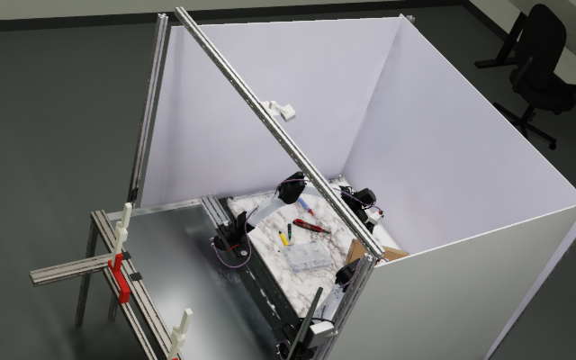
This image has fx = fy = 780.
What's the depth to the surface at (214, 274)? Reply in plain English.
The photo places the surface at (214, 274) at a depth of 3.35 meters.
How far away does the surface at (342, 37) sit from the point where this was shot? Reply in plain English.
Along the camera's viewing axis, the surface at (342, 37) is 3.46 meters out.
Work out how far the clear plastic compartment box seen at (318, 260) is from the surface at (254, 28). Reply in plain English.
The distance from the clear plastic compartment box seen at (318, 260) to the surface at (254, 28) is 1.07 meters.
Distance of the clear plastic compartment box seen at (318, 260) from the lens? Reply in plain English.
The camera is separated from the clear plastic compartment box seen at (318, 260) by 3.52 meters.
